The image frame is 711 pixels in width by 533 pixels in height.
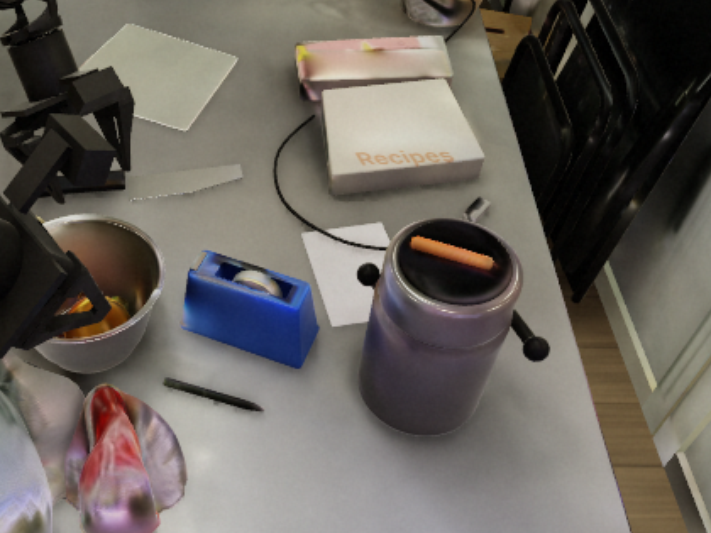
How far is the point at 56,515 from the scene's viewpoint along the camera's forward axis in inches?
29.76

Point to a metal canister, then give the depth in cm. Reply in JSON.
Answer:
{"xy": [459, 296], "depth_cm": 73.3}

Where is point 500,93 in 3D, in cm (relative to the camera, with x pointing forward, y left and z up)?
(128.8, -20.4, 25.3)

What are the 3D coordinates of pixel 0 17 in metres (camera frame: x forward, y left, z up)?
(1.308, 0.584, 0.408)

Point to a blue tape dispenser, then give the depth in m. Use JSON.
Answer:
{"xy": [227, 298], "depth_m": 0.873}

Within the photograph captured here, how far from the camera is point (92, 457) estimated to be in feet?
2.346

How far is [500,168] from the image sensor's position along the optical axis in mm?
1172

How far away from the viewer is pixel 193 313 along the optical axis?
2.962 feet

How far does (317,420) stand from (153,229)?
0.339 metres

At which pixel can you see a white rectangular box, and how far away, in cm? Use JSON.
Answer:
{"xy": [427, 115], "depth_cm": 116.9}

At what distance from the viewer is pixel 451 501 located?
0.824 metres

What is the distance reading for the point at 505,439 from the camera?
88.1 cm

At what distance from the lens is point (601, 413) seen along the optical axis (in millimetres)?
1898

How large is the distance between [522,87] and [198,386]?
136.5 centimetres

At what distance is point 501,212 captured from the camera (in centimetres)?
111.3
